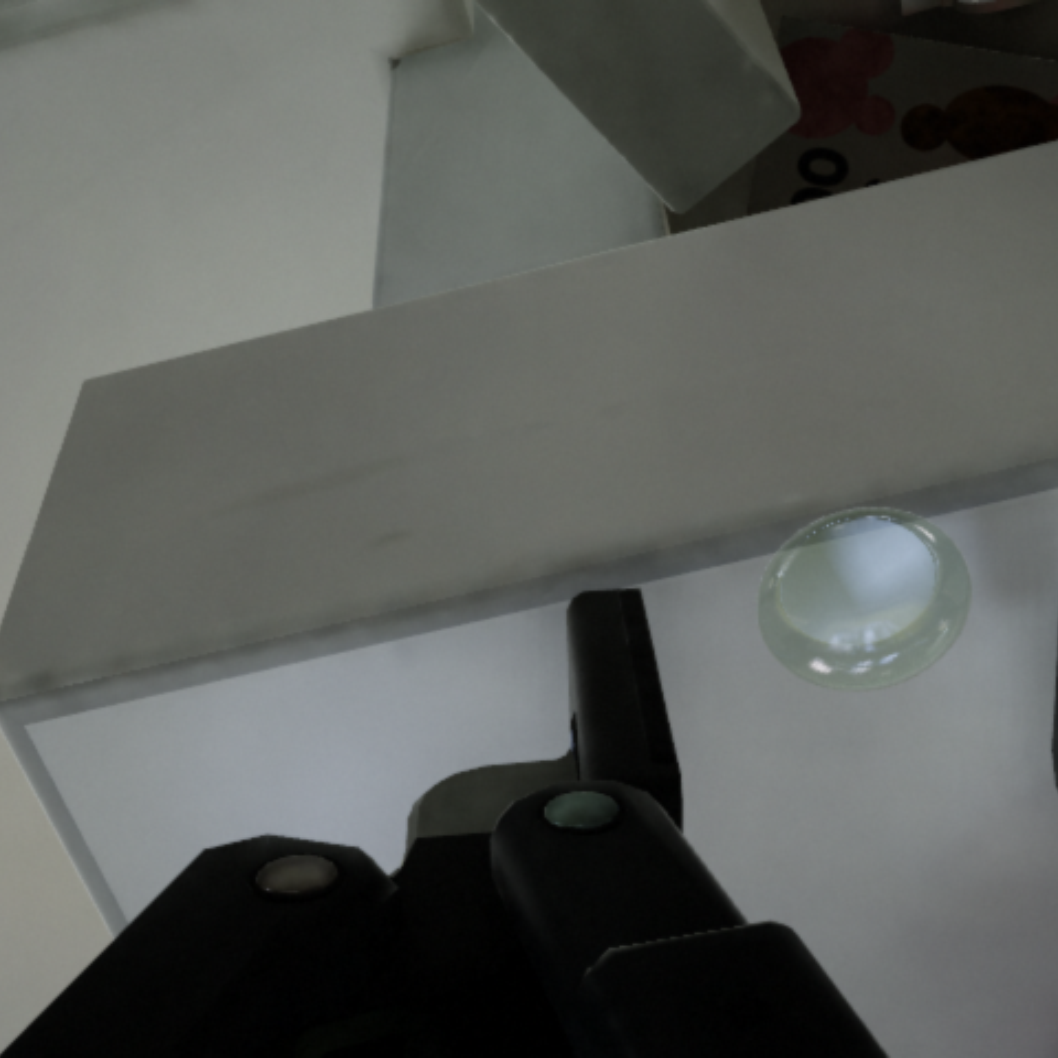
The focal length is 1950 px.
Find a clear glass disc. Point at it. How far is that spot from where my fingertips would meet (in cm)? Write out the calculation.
Where the fingertips would meet: at (846, 682), depth ≈ 17.2 cm
Clear glass disc: at (889, 583), depth ≈ 16.9 cm
Forward = object depth - fingertip depth = 16.9 - 17.2 = -0.3 cm
Right of the fingertips ≈ 0.3 cm
Down from the fingertips ≈ -0.9 cm
Straight-line distance = √(forward² + right² + down²) = √((-0.3)² + 0.3² + (-0.9)²) = 1.0 cm
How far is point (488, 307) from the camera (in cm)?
22.2
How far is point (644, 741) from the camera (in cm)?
13.8
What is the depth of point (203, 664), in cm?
18.0
